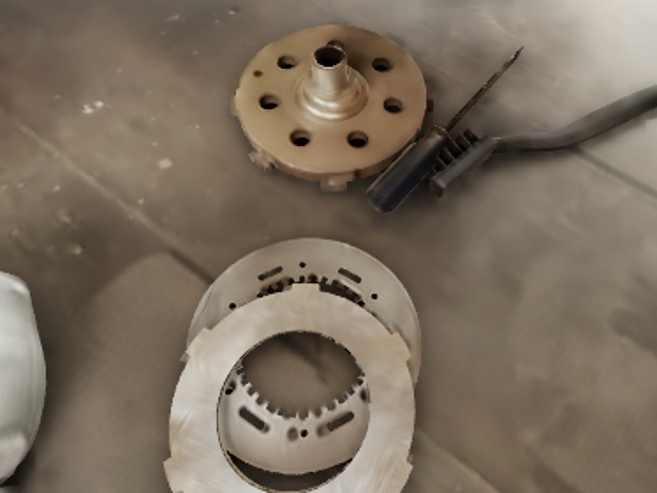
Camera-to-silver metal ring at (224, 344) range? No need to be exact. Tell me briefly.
Approximately 20 cm.
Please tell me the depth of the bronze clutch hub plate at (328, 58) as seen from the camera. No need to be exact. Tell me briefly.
Estimated at 23 cm.
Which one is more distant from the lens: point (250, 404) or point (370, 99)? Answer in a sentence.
It would be point (370, 99).
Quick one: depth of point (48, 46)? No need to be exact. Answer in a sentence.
Its depth is about 29 cm.
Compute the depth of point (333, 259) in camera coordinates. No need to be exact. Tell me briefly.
Around 22 cm.
